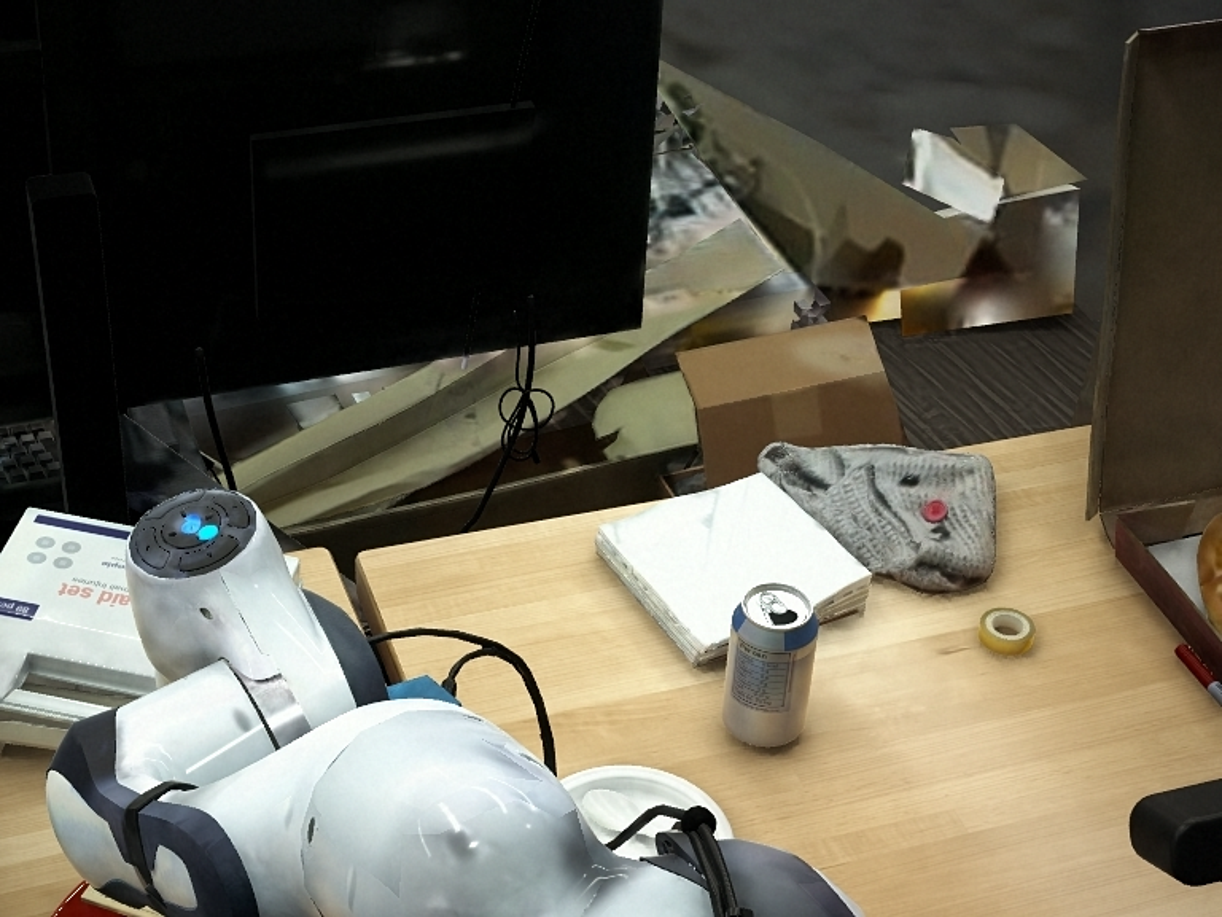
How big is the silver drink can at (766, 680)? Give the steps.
Physical size: about 12.9 cm
Endpoints: (758, 746), (780, 582)
Size in pixels = sqrt((780 - 758)^2 + (746 - 582)^2) = 165 px
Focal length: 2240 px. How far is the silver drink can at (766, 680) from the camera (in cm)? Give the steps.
Distance = focal length * physical size / size in pixels = 2240 * 12.9 / 165 = 175.1 cm
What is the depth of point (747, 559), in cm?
185.8
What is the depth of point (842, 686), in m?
1.795
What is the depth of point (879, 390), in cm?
331.4
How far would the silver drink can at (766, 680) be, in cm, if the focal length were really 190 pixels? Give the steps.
Distance = focal length * physical size / size in pixels = 190 * 12.9 / 165 = 14.9 cm
